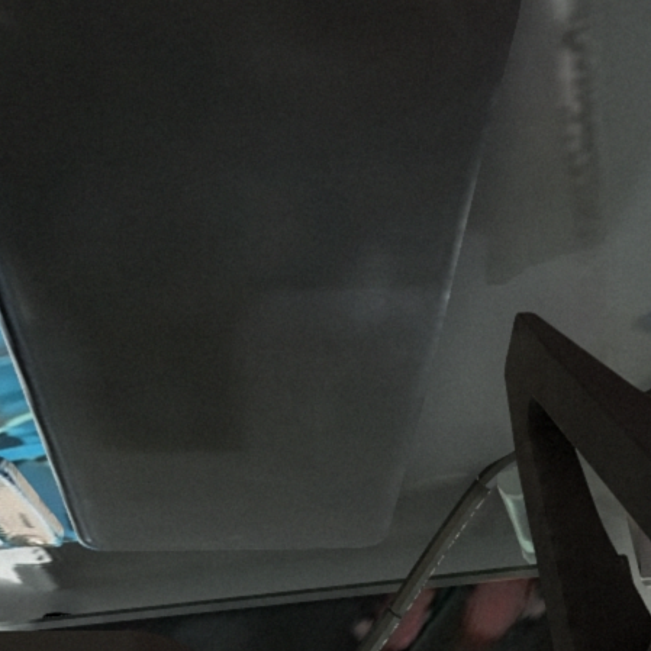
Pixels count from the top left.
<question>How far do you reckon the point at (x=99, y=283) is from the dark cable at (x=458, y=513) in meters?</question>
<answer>0.118</answer>
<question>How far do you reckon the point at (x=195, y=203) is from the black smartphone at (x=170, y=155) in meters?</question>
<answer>0.010</answer>
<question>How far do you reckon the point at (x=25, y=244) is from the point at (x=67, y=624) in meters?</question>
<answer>0.181</answer>
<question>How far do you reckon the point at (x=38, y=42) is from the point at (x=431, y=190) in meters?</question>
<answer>0.058</answer>
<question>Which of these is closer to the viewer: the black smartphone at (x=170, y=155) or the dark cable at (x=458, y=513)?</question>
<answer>black smartphone</answer>
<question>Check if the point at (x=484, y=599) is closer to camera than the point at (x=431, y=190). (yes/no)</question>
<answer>no</answer>
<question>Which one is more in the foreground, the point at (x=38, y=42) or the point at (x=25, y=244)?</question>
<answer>point at (x=38, y=42)</answer>
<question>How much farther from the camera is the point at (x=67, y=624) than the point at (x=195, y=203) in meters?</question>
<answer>0.150</answer>
